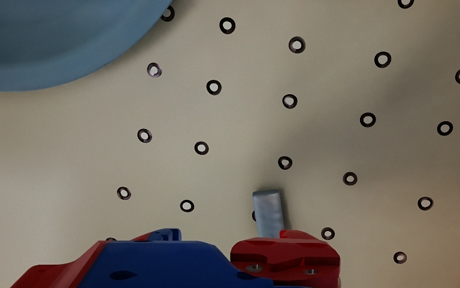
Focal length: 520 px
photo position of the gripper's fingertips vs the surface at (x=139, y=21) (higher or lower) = lower
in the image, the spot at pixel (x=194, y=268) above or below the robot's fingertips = below
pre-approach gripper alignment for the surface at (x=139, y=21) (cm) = left 3.1 / up 7.4
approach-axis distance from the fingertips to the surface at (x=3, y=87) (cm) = 2.5
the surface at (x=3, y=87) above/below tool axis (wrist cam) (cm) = up 5.0
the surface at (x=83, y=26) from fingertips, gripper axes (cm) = left 5.3 / up 7.2 / forward 2.4
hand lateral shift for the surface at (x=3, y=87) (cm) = left 8.5
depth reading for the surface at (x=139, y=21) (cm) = 18.3
